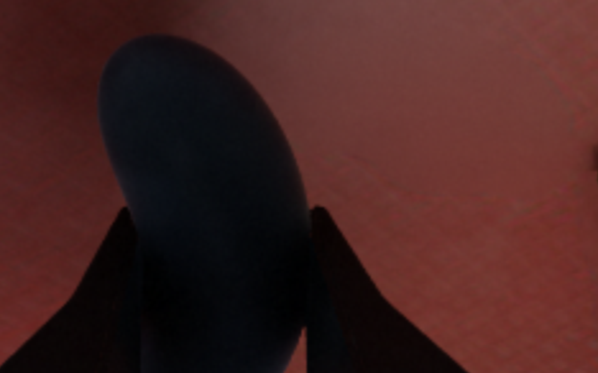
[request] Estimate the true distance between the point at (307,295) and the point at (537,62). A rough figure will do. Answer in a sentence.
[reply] The point at (307,295) and the point at (537,62) are 8 cm apart.
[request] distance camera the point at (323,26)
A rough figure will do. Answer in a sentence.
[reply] Along the camera's viewing axis, the point at (323,26) is 20 cm out.
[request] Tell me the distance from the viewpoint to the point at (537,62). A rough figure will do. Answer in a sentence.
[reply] The distance between the lens and the point at (537,62) is 22 cm.
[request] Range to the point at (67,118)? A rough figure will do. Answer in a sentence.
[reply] The distance between the camera and the point at (67,118) comes out to 21 cm.
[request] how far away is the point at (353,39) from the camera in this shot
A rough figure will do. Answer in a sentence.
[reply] The depth at the point at (353,39) is 21 cm.
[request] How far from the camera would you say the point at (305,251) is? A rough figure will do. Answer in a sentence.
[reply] From the viewpoint of this photo, the point at (305,251) is 16 cm away.
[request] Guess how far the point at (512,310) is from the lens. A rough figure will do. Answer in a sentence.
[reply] The distance between the lens and the point at (512,310) is 27 cm.
